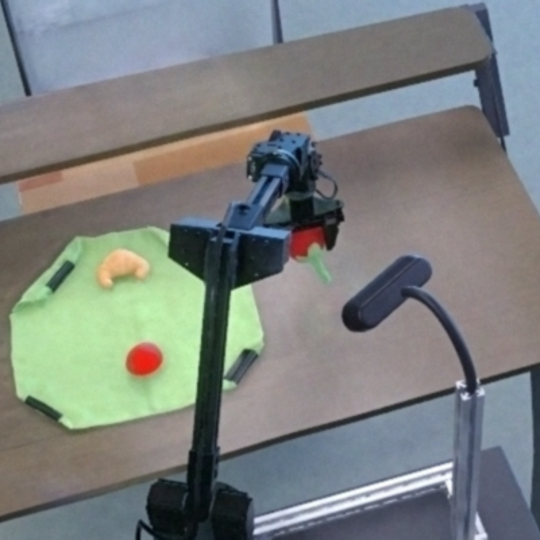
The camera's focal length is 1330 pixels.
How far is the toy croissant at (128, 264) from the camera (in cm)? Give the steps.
True size ≈ 6.1 cm
Edge pixels: (97, 272), (145, 260)
Size in pixels = √((145 - 97)² + (272 - 260)²) = 49 px
Distance = focal length · true size / size in pixels = 1330 · 6.1 / 49 = 165.6 cm
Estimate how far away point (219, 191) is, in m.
1.761
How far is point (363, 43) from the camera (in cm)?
174.3
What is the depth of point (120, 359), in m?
1.589
